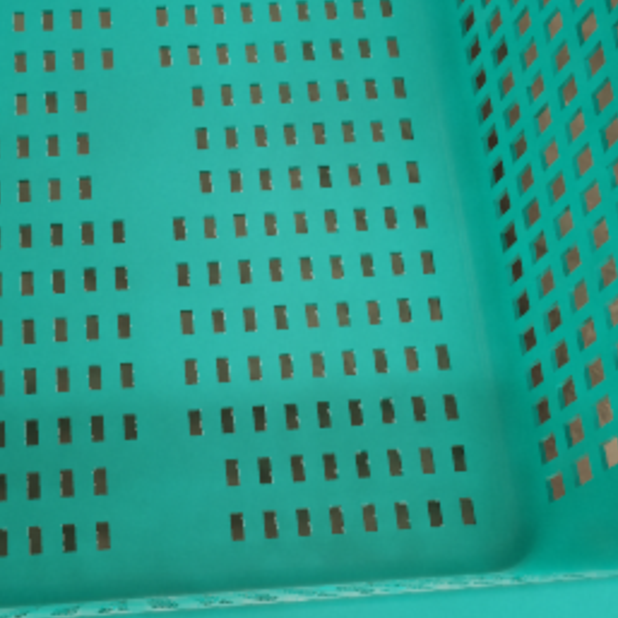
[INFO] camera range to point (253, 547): 353 mm
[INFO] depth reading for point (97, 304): 377 mm
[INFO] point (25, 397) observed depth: 363 mm
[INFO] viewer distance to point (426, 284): 392 mm
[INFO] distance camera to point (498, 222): 387 mm
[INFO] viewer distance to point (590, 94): 345 mm
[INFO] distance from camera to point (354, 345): 381 mm
